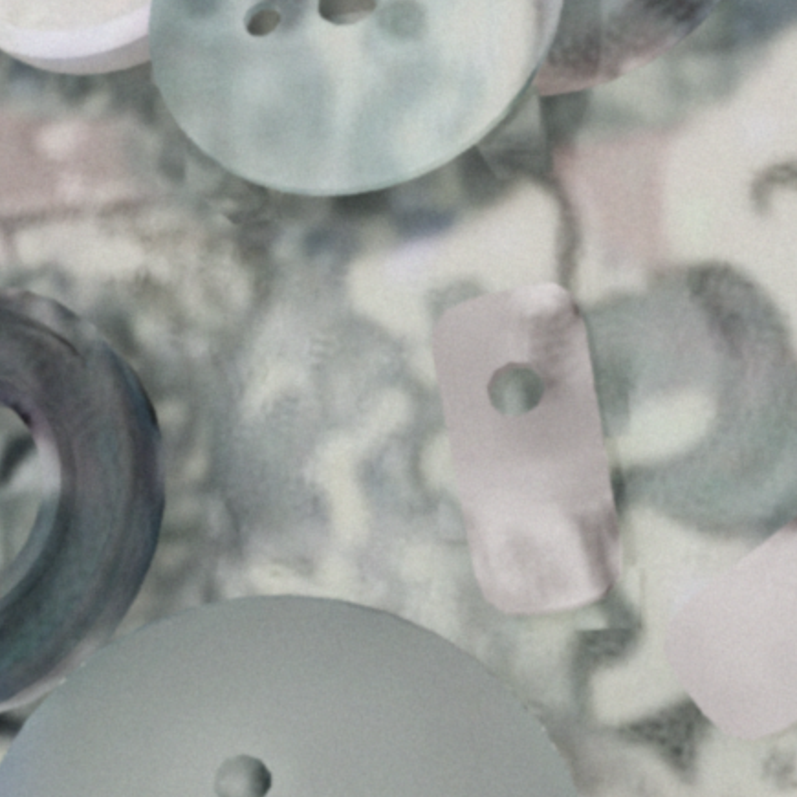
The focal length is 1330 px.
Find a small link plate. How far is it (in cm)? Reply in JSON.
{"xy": [563, 504], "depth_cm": 13.0}
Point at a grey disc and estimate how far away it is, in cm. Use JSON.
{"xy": [374, 724], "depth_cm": 9.2}
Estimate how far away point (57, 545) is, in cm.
14.0
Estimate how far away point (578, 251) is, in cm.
13.8
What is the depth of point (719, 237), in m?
0.133
